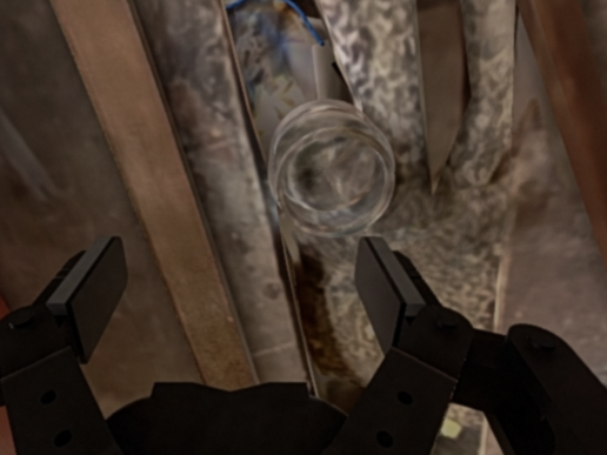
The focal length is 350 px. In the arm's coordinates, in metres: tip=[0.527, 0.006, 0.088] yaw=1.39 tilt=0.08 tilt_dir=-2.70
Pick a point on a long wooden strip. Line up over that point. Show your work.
Long wooden strip: pixel (122, 108)
Where the gripper would land: (254, 163)
Offset right in the image ≈ -0.086 m
Offset up in the image ≈ 0.039 m
Image right, in the arm's axes = (cos(yaw), sin(yaw)) = (cos(1.39), sin(1.39)) = (0.180, 0.984)
Image up, in the arm's axes = (-sin(yaw), cos(yaw)) = (-0.984, 0.180)
Move = offset right × image right + offset up × image up = -0.086 × (0.180, 0.984) + 0.039 × (-0.984, 0.180) = (-0.054, -0.078) m
Target = tip + move = (0.527, 0.006) + (-0.054, -0.078) = (0.473, -0.072) m
Length of the move = √((-0.054)² + (-0.078)²) = 0.095 m
Already lined up (within 0.02 m)? 0.095 ≥ 0.02, so no
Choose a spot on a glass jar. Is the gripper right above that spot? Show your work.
Glass jar: pixel (322, 121)
Where the gripper would land: (254, 163)
Offset right in the image ≈ 0.039 m
Offset up in the image ≈ 0.036 m
Image right, in the arm's axes = (cos(yaw), sin(yaw)) = (cos(1.39), sin(1.39)) = (0.180, 0.984)
Image up, in the arm's axes = (-sin(yaw), cos(yaw)) = (-0.984, 0.180)
Move = offset right × image right + offset up × image up = 0.039 × (0.180, 0.984) + 0.036 × (-0.984, 0.180) = (-0.028, 0.045) m
Target = tip + move = (0.527, 0.006) + (-0.028, 0.045) = (0.499, 0.051) m
Length of the move = √((-0.028)² + 0.045²) = 0.053 m
Lined up (within 0.02 m)? 0.053 ≥ 0.02, so no
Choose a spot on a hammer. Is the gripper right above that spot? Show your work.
Hammer: pixel (582, 112)
Where the gripper would land: (254, 163)
Offset right in the image ≈ 0.204 m
Offset up in the image ≈ 0.037 m
Image right, in the arm's axes = (cos(yaw), sin(yaw)) = (cos(1.39), sin(1.39)) = (0.180, 0.984)
Image up, in the arm's axes = (-sin(yaw), cos(yaw)) = (-0.984, 0.180)
Move = offset right × image right + offset up × image up = 0.204 × (0.180, 0.984) + 0.037 × (-0.984, 0.180) = (0.000, 0.207) m
Target = tip + move = (0.527, 0.006) + (0.000, 0.207) = (0.527, 0.213) m
Length of the move = √(0.000² + 0.207²) = 0.207 m
Lined up (within 0.02 m)? 0.207 ≥ 0.02, so no
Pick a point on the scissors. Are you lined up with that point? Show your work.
Scissors: pixel (446, 66)
Where the gripper would land: (254, 163)
Offset right in the image ≈ 0.117 m
Offset up in the image ≈ 0.064 m
Image right, in the arm's axes = (cos(yaw), sin(yaw)) = (cos(1.39), sin(1.39)) = (0.180, 0.984)
Image up, in the arm's axes = (-sin(yaw), cos(yaw)) = (-0.984, 0.180)
Move = offset right × image right + offset up × image up = 0.117 × (0.180, 0.984) + 0.064 × (-0.984, 0.180) = (-0.042, 0.127) m
Target = tip + move = (0.527, 0.006) + (-0.042, 0.127) = (0.485, 0.133) m
Length of the move = √((-0.042)² + 0.127²) = 0.134 m
Lined up (within 0.02 m)? 0.134 ≥ 0.02, so no
